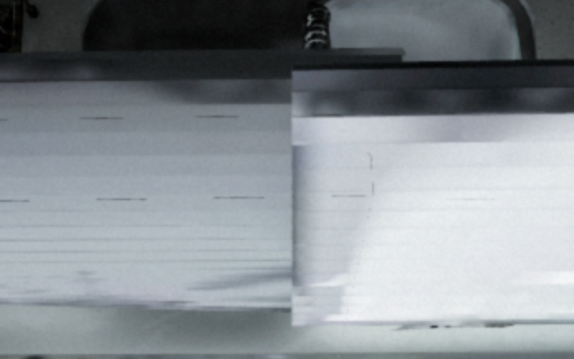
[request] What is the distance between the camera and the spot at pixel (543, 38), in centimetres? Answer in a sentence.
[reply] I'd say 205 cm.
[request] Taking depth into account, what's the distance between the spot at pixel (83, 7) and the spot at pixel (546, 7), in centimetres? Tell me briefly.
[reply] Roughly 70 cm in a straight line.
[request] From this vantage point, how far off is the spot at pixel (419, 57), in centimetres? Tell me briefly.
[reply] 226 cm.
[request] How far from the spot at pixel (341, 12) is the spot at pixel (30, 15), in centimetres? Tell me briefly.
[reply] Roughly 48 cm.
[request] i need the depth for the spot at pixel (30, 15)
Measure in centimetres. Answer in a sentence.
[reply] The depth is 205 cm.
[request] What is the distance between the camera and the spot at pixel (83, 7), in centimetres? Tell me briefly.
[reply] Around 207 cm.
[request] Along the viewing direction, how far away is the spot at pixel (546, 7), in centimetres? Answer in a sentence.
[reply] The spot at pixel (546, 7) sits about 206 cm away.
